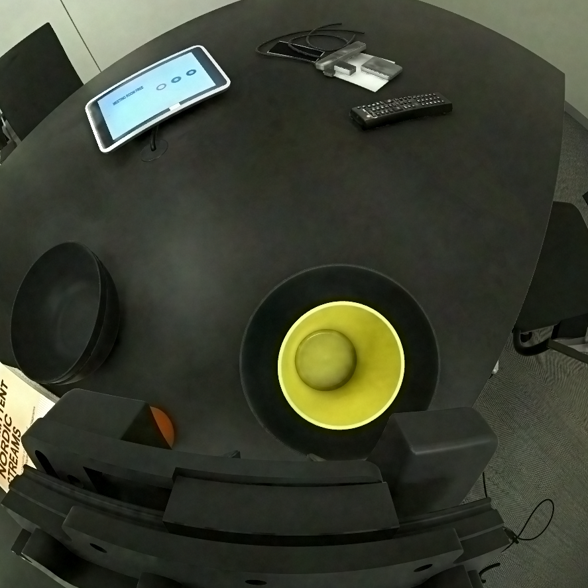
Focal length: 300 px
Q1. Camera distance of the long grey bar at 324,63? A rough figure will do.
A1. 47 cm.

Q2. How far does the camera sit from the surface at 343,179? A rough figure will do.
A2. 38 cm.

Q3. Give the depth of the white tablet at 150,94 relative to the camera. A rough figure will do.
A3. 41 cm.

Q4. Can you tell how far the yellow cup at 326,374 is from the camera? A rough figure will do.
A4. 25 cm.

